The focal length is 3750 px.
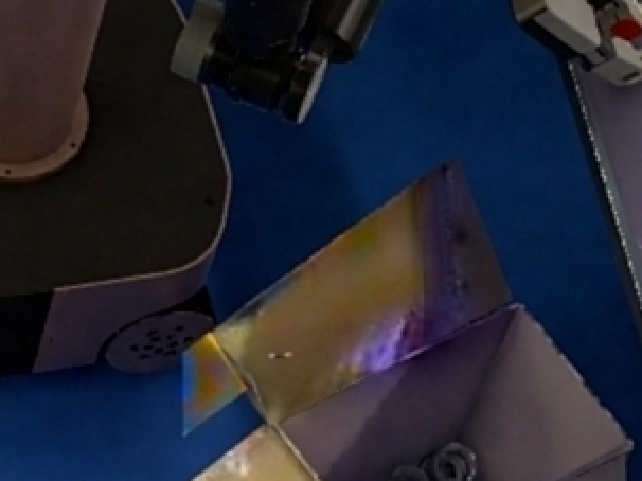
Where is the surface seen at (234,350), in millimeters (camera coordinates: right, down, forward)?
(-95, 121, 4114)

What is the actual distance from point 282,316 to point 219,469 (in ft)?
0.598

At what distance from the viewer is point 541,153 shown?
4.887 m

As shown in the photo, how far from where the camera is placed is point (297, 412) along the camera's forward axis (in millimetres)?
4169

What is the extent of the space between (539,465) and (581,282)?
1.411 ft

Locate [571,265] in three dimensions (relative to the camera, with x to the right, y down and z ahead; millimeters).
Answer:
(320, 33, 4802)

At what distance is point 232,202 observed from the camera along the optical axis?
474.9 centimetres

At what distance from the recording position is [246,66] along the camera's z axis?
3.608 meters

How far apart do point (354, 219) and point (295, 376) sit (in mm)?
641

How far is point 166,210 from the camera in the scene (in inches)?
174.26

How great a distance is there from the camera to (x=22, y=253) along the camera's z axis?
4.355m

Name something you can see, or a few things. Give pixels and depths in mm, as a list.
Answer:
- cardboard box (390, 390): 4293 mm

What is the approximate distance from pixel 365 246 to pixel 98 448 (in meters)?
0.502

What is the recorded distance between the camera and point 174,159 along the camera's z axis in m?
4.467

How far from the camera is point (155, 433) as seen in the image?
4548mm
